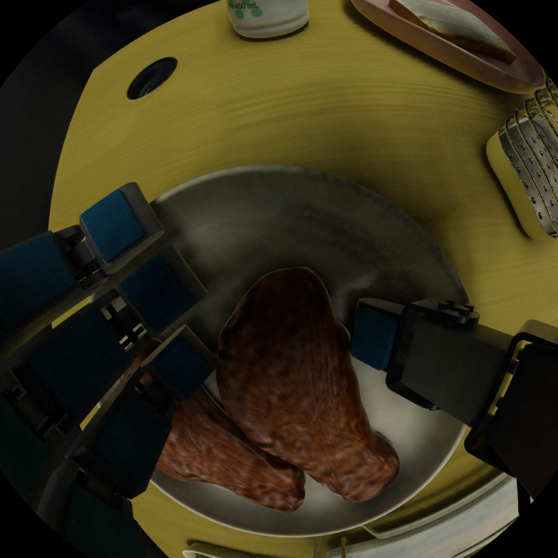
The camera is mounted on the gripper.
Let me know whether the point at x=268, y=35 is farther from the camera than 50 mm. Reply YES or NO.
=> YES
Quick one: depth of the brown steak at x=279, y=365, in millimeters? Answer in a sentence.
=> As far as I can tell, the brown steak at x=279, y=365 is 97 mm from the camera.
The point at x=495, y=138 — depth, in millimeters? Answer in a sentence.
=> In camera coordinates, the point at x=495, y=138 has a depth of 76 mm.
